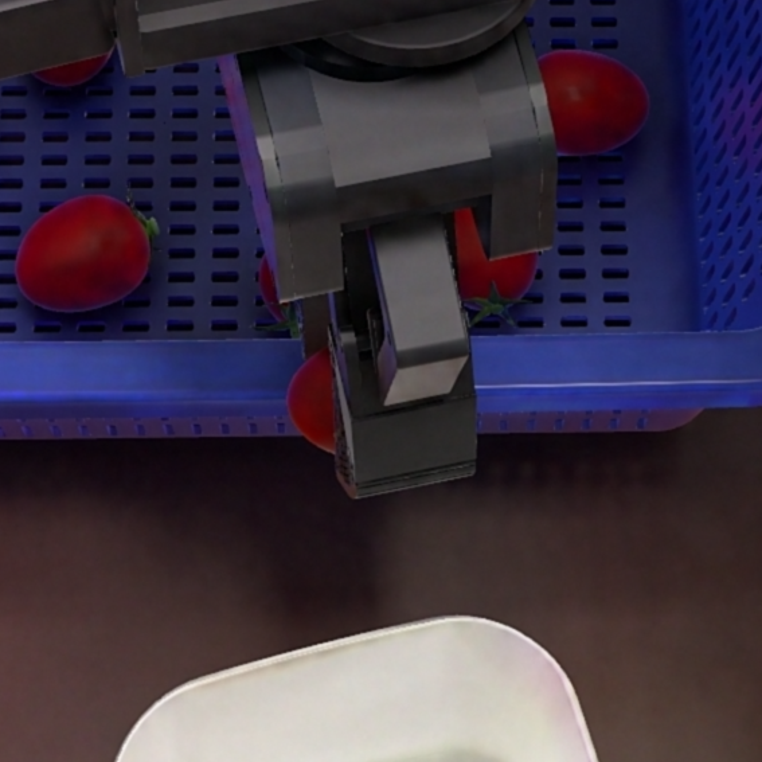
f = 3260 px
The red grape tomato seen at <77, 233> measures 40 mm across.
